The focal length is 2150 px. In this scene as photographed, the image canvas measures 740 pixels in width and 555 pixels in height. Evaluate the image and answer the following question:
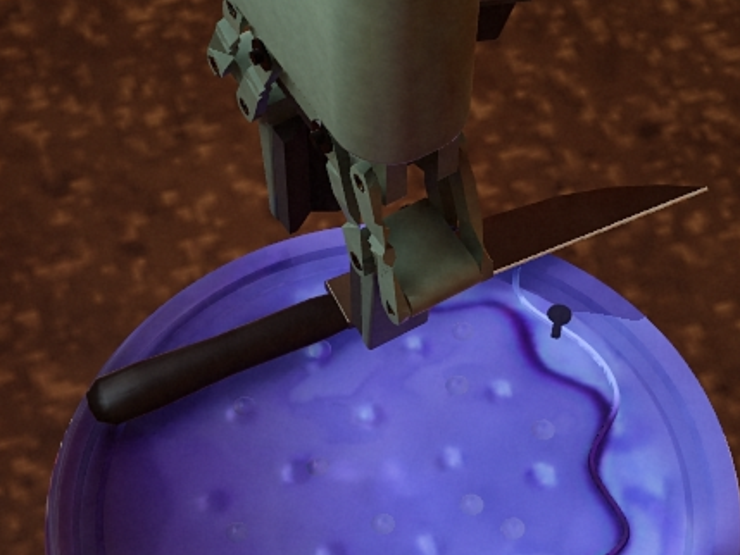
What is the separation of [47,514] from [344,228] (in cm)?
16.1

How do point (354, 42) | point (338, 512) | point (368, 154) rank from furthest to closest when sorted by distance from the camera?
point (338, 512), point (368, 154), point (354, 42)

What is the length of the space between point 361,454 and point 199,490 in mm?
56

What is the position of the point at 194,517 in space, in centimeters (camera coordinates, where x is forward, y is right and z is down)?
(71.4, -5.8, 8.0)

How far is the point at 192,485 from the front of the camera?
721mm

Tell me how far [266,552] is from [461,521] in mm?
65

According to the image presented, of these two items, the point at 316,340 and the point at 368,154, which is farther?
the point at 316,340

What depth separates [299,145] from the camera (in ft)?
2.224

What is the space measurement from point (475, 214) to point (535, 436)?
133 millimetres

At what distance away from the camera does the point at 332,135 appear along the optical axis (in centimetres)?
60.4

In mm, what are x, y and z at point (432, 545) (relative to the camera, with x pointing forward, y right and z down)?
(707, 20, 88)

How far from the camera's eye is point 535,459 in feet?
2.374

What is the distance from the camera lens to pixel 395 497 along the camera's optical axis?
0.717 meters

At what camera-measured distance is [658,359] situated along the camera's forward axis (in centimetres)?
74.5

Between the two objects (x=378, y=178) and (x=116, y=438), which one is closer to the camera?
(x=378, y=178)

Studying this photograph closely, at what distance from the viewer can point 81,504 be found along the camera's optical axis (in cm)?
72.0

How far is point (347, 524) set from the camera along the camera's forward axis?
712 mm

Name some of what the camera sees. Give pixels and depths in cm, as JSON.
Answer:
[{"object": "knife", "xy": [125, 397], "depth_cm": 72.1}]
